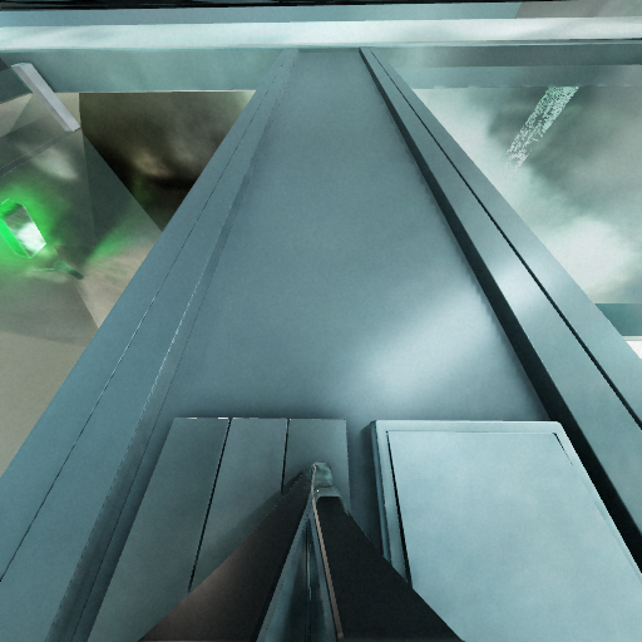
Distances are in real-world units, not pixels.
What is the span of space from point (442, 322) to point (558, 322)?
6.3 cm

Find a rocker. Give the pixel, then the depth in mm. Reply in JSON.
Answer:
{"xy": [126, 608], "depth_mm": 63}

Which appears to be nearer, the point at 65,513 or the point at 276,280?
the point at 65,513

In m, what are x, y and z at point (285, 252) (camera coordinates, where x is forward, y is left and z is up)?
(0.164, 0.031, 0.059)

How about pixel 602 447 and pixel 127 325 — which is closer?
pixel 602 447

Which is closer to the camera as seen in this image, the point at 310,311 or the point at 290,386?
the point at 290,386

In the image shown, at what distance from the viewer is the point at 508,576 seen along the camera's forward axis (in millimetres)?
64

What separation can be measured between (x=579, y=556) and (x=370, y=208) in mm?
237

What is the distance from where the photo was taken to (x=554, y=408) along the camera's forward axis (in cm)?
9.8

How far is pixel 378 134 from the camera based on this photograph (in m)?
0.291

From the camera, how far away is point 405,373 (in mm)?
112

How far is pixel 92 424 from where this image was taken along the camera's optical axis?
0.091m

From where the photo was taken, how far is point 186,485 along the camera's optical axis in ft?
0.263

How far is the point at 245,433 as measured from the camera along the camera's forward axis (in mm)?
91

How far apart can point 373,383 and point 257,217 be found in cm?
18.4

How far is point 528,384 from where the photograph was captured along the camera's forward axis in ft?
0.355

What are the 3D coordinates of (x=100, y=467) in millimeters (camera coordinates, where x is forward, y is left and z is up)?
(82, 95, -63)

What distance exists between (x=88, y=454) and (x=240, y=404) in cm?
6.4
